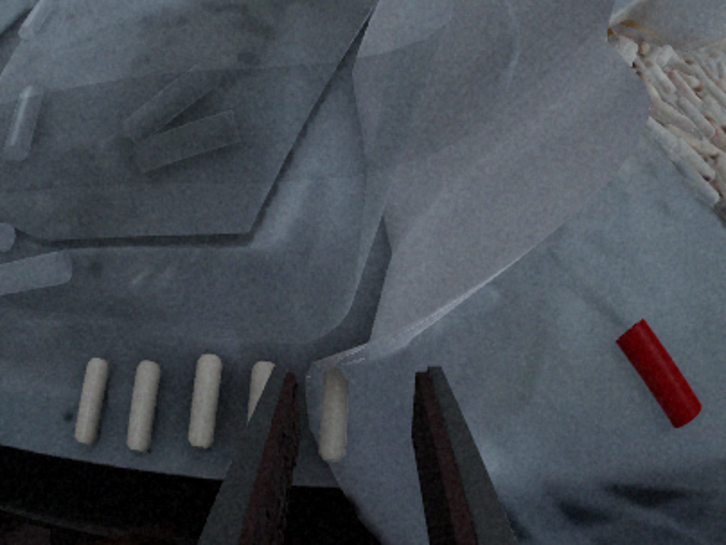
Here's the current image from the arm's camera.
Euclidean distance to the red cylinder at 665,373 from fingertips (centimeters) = 12.0
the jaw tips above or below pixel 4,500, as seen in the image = above
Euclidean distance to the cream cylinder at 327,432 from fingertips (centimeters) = 3.2
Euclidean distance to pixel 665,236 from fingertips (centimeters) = 18.3
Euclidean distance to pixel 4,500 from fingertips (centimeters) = 27.0
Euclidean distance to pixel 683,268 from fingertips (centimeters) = 17.9
